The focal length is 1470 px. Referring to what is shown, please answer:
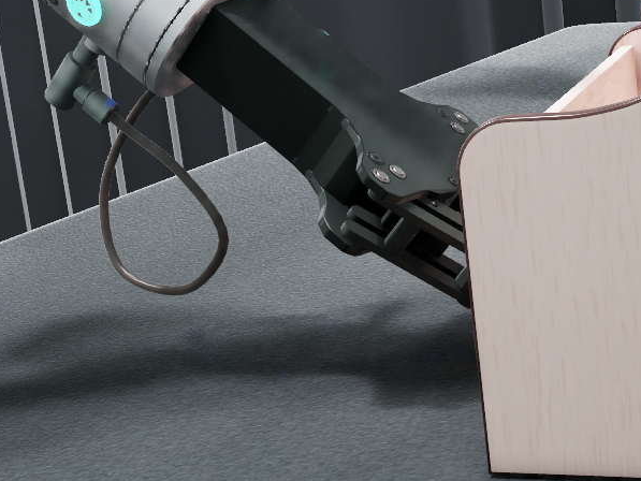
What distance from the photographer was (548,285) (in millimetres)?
377

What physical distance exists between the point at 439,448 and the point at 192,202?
37.7 centimetres

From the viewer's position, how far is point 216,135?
191.6 centimetres

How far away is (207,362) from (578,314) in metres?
0.184

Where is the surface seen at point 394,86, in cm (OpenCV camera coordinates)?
(8.7, -18.1, 171.4)

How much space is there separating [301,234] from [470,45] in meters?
1.020

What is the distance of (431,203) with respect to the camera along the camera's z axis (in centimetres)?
44.9

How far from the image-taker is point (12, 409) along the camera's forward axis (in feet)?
1.653

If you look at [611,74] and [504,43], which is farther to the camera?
[504,43]

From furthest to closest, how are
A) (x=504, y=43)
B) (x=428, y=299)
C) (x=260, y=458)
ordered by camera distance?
1. (x=504, y=43)
2. (x=428, y=299)
3. (x=260, y=458)

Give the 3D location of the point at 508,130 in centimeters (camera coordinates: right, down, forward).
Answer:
(4.8, -2.8, 37.0)

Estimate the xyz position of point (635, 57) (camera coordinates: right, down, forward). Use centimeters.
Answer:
(11.2, -6.5, 51.6)

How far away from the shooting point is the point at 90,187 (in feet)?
6.745

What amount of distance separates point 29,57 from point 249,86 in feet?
5.431

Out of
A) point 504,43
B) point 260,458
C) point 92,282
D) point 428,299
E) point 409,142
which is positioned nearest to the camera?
point 260,458

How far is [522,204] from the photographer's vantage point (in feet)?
1.227

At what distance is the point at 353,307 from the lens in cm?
56.4

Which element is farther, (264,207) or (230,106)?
(264,207)

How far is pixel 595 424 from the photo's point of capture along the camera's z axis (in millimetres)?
384

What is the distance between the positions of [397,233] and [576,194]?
3.37 inches

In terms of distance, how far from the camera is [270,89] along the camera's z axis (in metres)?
0.464

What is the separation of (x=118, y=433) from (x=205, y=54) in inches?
4.84
